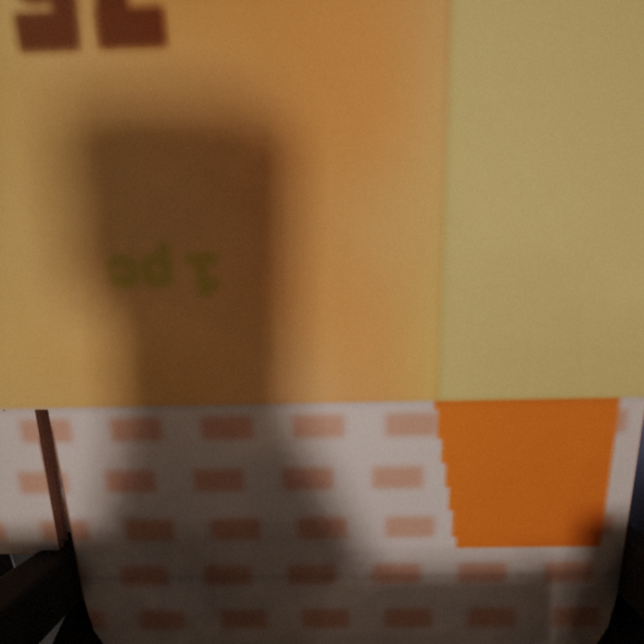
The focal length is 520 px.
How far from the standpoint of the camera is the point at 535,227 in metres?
0.070

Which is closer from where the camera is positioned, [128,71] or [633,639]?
[128,71]

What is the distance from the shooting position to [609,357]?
0.246 feet

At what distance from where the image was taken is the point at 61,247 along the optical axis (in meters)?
0.072

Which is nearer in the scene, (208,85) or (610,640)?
(208,85)

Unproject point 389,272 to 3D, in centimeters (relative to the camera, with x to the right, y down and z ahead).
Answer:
(0.9, -0.7, 7.2)

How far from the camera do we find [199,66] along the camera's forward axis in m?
0.066

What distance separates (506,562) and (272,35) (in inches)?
3.36

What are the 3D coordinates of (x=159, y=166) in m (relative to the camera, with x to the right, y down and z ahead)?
(-0.022, -0.021, 0.069)

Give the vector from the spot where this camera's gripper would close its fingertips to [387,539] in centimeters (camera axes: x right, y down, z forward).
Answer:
(0.6, -0.7, -2.3)

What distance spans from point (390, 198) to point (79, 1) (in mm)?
46

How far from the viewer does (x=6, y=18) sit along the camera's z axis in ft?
0.213

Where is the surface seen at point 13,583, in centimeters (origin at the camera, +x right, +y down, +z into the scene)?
(-4.5, 3.8, 7.6)

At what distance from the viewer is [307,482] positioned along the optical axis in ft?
0.267

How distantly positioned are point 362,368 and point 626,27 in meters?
0.055

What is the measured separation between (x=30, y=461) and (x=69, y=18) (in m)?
0.064

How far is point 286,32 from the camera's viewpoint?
0.065 meters

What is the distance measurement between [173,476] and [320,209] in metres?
0.047

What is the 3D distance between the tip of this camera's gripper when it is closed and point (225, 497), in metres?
0.035

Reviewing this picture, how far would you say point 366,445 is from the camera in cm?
7.9

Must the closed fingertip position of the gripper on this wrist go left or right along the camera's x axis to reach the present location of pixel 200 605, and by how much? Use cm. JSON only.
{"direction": "left", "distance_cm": 2.5}

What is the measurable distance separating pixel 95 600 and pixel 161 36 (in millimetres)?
88

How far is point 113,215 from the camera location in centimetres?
7.1
